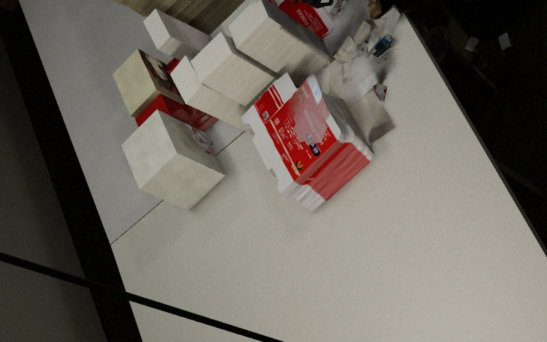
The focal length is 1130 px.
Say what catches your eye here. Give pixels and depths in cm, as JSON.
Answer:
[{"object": "white parcel", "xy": [179, 172], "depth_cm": 350.3}, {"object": "cream parcel", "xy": [140, 89], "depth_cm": 370.1}]

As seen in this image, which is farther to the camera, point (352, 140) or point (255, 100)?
point (255, 100)

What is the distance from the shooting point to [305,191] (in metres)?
3.276

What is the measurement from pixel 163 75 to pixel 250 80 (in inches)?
19.85

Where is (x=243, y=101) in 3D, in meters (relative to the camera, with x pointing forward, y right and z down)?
(3.444, -0.093, -0.212)

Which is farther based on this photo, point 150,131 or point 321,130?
point 150,131

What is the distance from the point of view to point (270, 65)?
3395 millimetres

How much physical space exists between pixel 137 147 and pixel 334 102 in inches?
26.17

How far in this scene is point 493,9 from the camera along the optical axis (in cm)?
404.7

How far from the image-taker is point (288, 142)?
3286 mm

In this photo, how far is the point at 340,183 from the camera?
3.277 meters

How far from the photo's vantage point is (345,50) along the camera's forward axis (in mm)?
3385

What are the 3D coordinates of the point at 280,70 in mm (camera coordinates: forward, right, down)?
(3426, 21, -304)

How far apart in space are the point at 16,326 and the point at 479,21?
2192mm

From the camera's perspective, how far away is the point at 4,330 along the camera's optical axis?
448.6cm

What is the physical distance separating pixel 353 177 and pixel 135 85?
0.878 metres

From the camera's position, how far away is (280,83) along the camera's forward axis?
3378 millimetres
